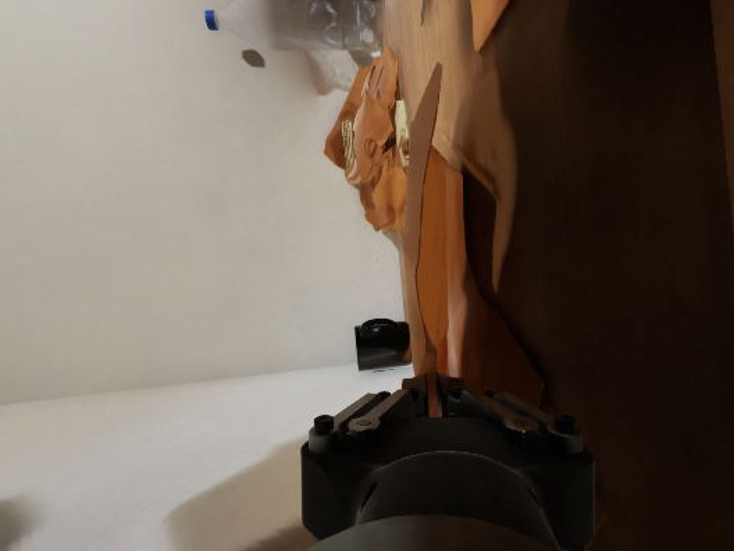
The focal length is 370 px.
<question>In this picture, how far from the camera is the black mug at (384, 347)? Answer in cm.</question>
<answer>65.3 cm</answer>
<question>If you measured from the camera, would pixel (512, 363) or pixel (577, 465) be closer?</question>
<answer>pixel (577, 465)</answer>
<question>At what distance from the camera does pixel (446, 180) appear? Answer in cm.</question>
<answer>35.1 cm</answer>
